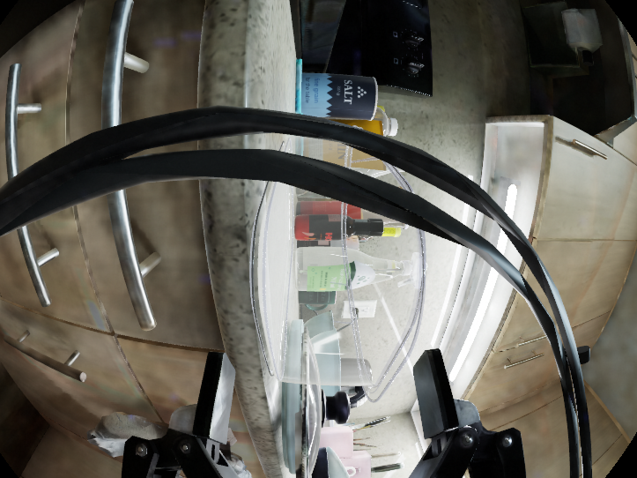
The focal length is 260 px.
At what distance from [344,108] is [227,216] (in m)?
0.38

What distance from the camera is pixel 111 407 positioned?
0.765 feet

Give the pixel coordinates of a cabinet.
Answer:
(581,202)

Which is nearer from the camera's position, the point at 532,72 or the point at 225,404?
the point at 225,404

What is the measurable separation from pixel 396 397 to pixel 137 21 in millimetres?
1428

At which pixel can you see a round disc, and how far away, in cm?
(287, 391), 18.9 cm

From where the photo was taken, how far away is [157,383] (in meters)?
0.21

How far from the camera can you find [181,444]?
0.06 metres

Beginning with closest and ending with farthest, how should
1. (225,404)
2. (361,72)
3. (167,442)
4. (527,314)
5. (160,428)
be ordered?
(167,442) < (225,404) < (160,428) < (361,72) < (527,314)

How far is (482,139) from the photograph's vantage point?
0.68m

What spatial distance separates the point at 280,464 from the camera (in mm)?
210

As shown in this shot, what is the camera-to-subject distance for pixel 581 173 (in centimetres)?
42.6

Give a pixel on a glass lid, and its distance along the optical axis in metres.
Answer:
(312,407), 0.191 metres

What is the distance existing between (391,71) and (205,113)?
2.045 ft

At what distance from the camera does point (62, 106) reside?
0.367 ft

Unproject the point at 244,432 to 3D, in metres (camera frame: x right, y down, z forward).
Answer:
(-0.086, 0.229, 0.240)

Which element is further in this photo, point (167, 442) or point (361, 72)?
point (361, 72)

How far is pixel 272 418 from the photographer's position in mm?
174

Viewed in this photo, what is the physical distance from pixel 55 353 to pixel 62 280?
16.7 cm

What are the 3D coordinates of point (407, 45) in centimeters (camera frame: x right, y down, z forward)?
(21.8, -46.6, 48.3)

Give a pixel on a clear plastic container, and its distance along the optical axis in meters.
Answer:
(340, 334), 0.092 meters
